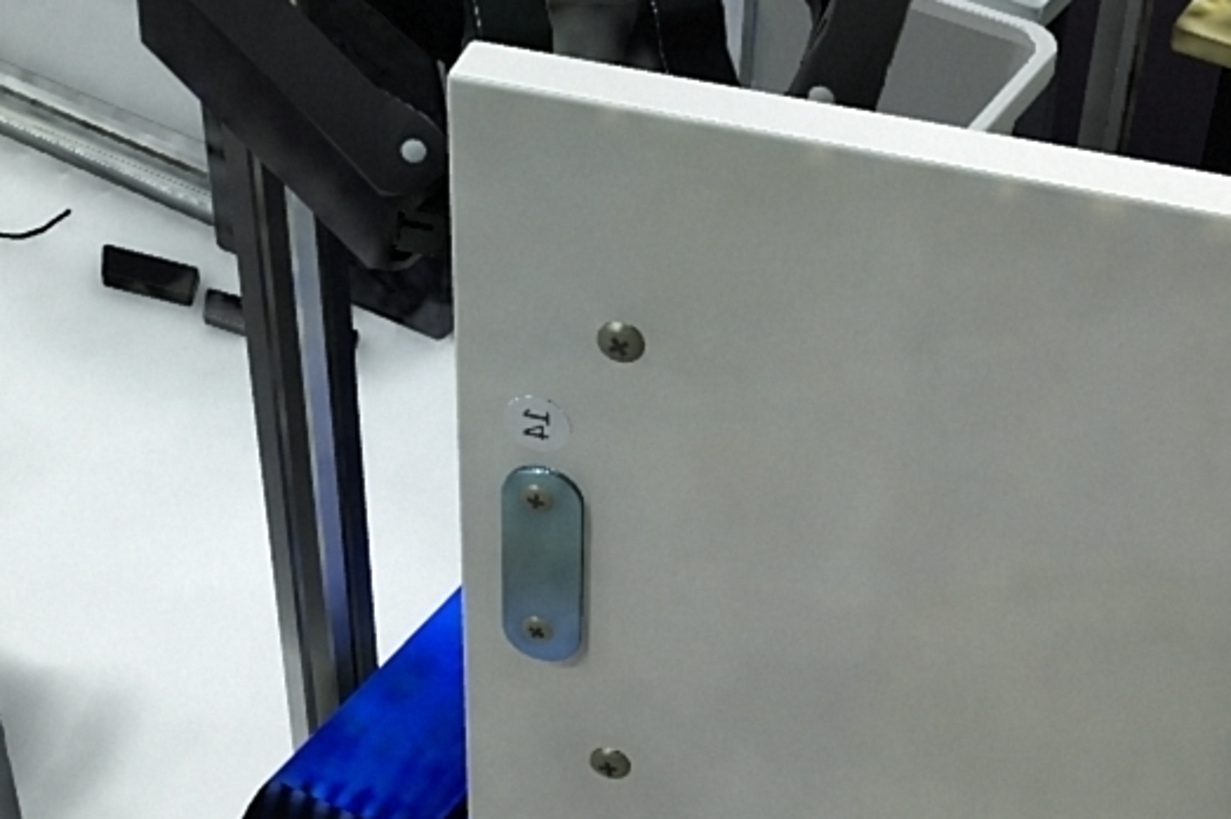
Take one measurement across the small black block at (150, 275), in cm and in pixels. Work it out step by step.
Real size ≈ 8.7 cm
Edge pixels: (101, 263), (197, 287)
Size in pixels = √((197 - 101)² + (287 - 263)²) = 99 px
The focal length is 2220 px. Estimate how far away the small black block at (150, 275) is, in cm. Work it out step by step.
Depth = focal length · real size / size in pixels = 2220 · 8.7 / 99 = 195.1 cm
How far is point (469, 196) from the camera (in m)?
0.275
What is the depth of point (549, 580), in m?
0.311
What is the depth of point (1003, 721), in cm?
31.2
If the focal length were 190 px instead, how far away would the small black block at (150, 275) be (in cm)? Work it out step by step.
Depth = focal length · real size / size in pixels = 190 · 8.7 / 99 = 16.7 cm
